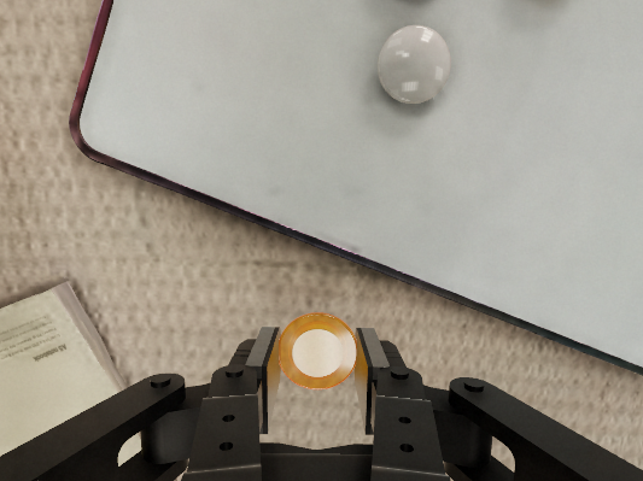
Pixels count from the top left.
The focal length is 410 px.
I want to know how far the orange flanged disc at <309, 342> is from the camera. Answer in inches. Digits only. 5.9
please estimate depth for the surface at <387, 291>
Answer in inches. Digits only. 7.5
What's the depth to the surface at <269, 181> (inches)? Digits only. 7.0
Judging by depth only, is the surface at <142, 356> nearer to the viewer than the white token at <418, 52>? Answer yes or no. No.
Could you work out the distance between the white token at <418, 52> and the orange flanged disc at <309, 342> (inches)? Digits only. 4.7
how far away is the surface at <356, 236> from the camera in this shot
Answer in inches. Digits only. 7.2
